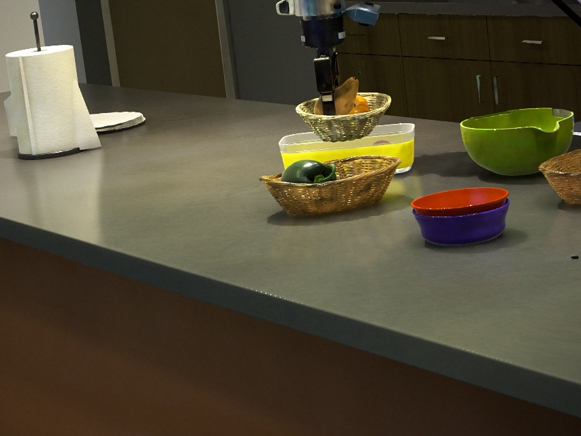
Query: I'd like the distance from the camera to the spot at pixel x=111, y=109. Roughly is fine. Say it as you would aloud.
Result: Four hundred twenty-six centimetres.
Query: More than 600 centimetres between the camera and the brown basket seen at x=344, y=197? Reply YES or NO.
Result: NO.
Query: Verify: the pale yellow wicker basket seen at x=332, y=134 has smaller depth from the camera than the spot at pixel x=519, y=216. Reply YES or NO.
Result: NO.
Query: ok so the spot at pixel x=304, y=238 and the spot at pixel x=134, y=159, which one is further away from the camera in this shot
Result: The spot at pixel x=134, y=159.
